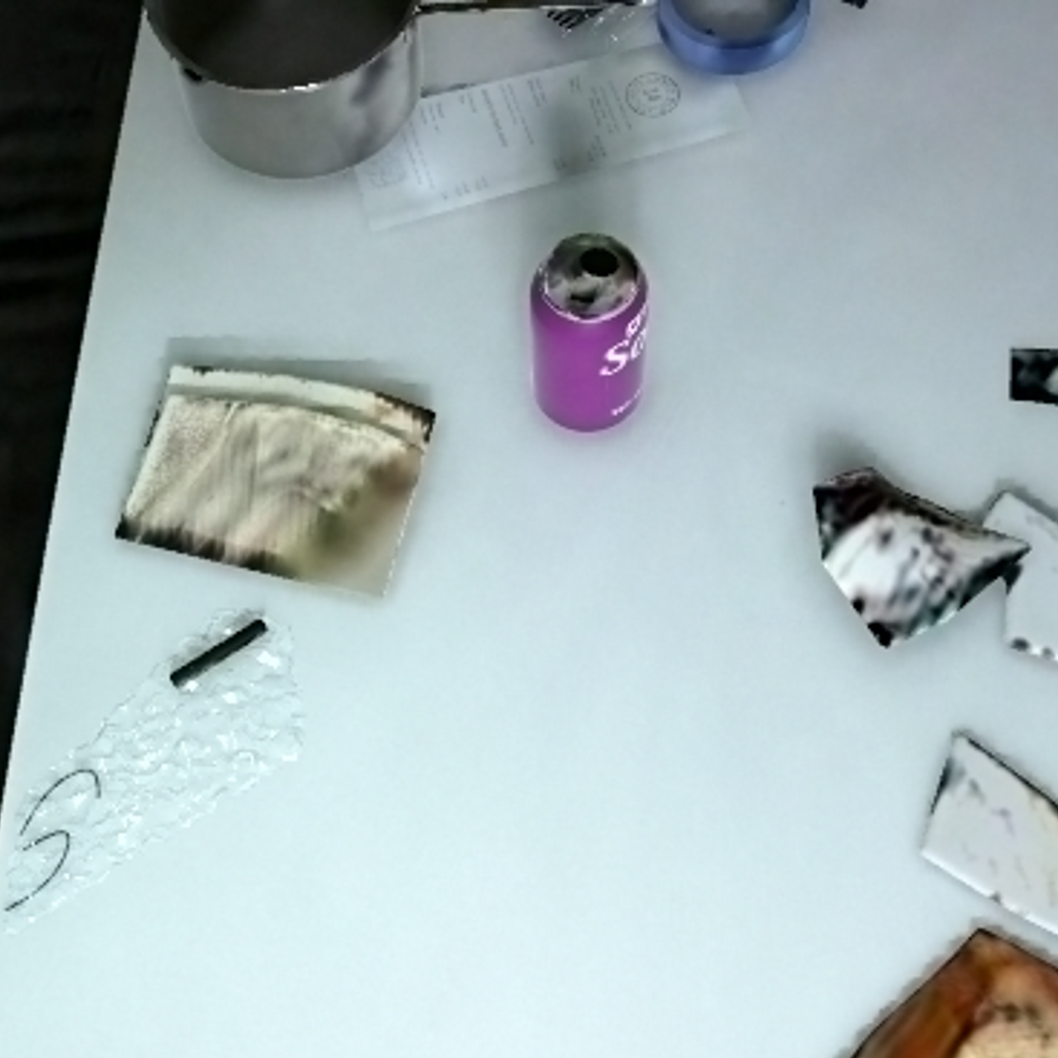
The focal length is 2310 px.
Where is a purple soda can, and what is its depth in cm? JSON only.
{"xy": [603, 318], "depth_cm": 125.2}
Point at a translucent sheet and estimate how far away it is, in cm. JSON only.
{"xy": [676, 102], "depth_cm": 144.4}
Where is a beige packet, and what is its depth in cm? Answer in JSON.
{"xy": [232, 451], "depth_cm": 136.3}
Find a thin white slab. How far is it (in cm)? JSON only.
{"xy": [1056, 629], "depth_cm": 126.8}
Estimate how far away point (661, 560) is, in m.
1.321
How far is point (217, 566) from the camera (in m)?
1.353
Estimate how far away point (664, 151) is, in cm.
143.3
